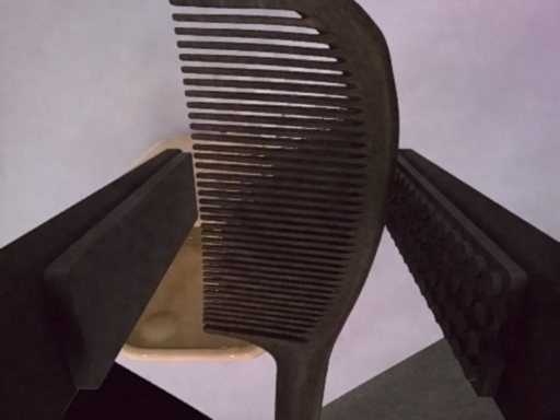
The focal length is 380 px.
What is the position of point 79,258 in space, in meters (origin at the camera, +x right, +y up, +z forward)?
(-0.026, -0.006, 0.049)

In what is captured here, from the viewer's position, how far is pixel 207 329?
0.129m

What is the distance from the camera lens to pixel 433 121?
23.0cm

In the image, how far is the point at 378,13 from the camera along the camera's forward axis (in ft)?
0.668

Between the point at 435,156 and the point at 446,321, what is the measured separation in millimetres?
201

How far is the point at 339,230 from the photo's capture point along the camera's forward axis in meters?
0.102

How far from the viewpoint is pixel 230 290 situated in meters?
0.119

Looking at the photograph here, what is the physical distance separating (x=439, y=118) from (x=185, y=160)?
0.184 metres

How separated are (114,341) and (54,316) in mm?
13

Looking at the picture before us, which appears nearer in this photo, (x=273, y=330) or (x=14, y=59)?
(x=273, y=330)

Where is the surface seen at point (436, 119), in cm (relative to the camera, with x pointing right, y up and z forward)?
(9.6, 5.5, 22.9)

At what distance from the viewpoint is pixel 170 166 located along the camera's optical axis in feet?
0.295

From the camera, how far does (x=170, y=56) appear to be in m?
0.220

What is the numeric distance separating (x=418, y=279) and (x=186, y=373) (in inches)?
12.99

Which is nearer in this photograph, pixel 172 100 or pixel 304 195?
pixel 304 195

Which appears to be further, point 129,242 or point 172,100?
point 172,100

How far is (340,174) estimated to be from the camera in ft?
0.312
